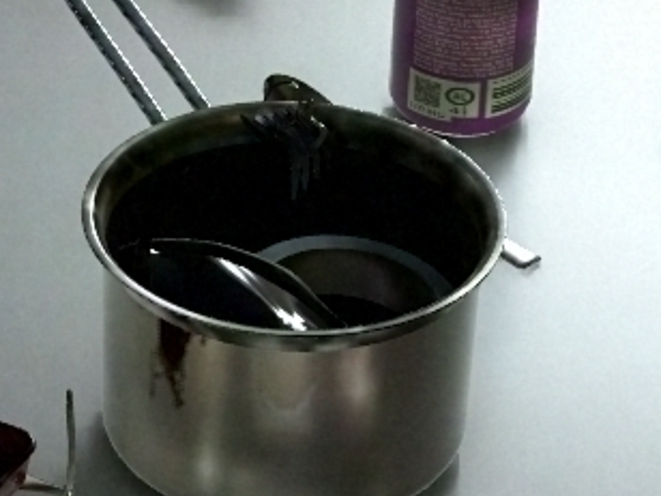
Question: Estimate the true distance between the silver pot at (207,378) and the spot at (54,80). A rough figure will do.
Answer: 0.4 m

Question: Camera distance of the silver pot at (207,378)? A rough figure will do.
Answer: 2.1 m

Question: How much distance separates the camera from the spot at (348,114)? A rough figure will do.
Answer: 2.2 m

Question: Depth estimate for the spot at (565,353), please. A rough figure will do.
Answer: 2.3 m

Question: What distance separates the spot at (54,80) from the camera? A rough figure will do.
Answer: 2.4 m

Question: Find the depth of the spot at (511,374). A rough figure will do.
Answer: 2.2 m

